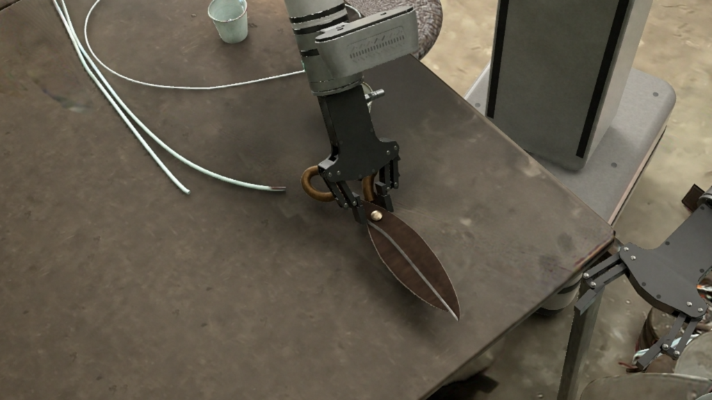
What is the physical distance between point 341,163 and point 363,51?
0.150 metres

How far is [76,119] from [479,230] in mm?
534

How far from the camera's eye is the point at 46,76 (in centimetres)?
110.2

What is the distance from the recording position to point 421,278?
0.854 metres

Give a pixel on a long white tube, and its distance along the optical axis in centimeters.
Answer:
(222,178), 97.9 centimeters

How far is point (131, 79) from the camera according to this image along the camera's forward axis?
1.077m

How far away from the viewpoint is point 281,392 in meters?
0.838

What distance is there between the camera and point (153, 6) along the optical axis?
1166 mm

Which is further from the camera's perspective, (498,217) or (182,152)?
(182,152)

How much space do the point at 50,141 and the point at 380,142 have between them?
0.448 metres

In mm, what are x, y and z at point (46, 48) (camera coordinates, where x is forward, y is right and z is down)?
(1131, -426, -208)

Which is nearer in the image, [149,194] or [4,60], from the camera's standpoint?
[149,194]

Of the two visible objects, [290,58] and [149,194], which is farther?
[290,58]

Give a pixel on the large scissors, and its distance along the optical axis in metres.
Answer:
(384,237), 0.884 metres

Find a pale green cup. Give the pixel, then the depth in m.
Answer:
(222,12), 1.114 m

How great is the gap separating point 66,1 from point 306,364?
0.674m

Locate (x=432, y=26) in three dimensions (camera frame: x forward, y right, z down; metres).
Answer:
(1.540, 0.143, -0.327)

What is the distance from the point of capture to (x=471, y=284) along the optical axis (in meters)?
0.892

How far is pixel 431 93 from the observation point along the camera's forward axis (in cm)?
104.6

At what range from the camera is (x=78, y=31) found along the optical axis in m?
1.147
